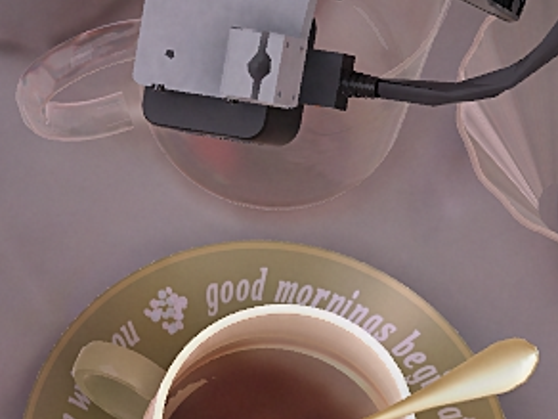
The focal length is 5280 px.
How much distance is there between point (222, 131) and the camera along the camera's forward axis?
1526 millimetres

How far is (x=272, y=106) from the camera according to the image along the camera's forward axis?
1521 mm

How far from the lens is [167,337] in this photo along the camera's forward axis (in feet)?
5.895

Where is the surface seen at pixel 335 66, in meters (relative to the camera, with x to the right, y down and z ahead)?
(0.016, -0.041, 1.515)

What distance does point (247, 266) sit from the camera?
180.4 cm

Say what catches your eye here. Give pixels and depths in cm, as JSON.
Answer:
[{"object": "gold spoon", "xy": [515, 354], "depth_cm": 171.4}]

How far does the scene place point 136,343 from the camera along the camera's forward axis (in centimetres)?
179.3

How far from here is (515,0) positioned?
1.609 m

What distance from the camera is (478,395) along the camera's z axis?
1.719 meters

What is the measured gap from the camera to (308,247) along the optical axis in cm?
180.6

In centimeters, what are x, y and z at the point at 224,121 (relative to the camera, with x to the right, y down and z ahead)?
(-1.6, -2.5, 152.6)
